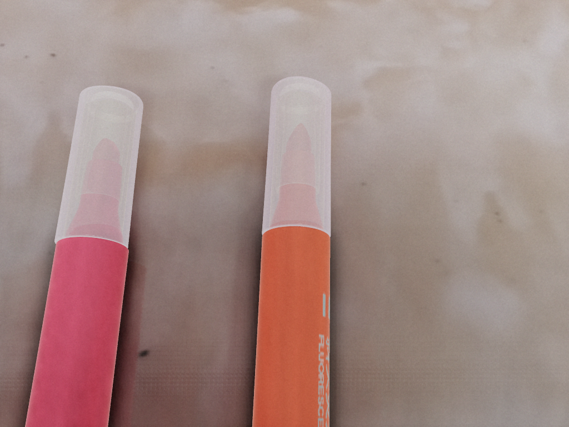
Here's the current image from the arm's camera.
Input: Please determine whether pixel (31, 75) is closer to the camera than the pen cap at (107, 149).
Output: No
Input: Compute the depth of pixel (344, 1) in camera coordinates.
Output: 0.147 m
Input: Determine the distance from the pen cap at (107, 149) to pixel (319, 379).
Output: 0.066 m
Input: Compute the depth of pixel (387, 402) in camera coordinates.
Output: 0.110 m
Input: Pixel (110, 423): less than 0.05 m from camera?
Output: No
